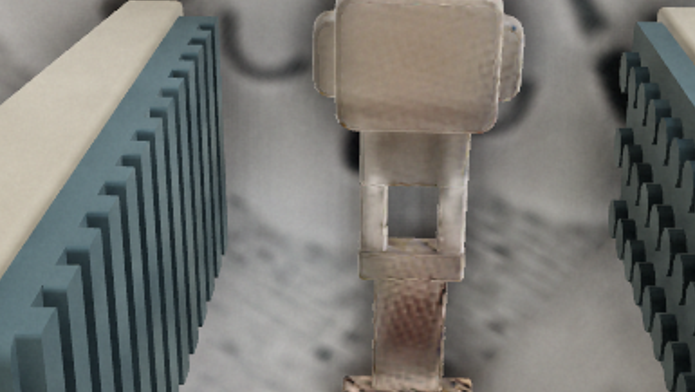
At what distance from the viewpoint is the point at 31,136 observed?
0.071 m

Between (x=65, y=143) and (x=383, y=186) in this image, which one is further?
(x=383, y=186)

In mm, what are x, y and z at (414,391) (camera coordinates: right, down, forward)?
(6, 18, 123)

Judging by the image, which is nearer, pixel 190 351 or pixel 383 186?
pixel 190 351

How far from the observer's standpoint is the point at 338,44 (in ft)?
0.337

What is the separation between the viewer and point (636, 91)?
0.093 m

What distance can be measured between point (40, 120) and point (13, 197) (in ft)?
0.039

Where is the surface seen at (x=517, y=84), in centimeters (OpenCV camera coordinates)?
(1.4, -0.9, 10.5)

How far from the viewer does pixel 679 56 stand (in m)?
0.090

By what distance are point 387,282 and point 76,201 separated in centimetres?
5.5

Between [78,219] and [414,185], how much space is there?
0.052 meters

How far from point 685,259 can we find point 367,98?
35mm

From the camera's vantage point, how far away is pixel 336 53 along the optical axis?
103 millimetres

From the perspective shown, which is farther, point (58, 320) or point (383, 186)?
point (383, 186)

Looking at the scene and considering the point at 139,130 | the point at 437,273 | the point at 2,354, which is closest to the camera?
the point at 2,354

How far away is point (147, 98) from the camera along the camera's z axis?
8.0cm

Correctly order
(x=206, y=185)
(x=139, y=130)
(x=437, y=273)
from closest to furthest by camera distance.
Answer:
1. (x=139, y=130)
2. (x=206, y=185)
3. (x=437, y=273)

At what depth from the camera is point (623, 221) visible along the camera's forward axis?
0.323 feet

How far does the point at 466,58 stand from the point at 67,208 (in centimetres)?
4.7

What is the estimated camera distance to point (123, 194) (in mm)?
67

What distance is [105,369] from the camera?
63mm

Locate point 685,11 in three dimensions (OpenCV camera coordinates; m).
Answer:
(0.026, -0.014, 0.099)
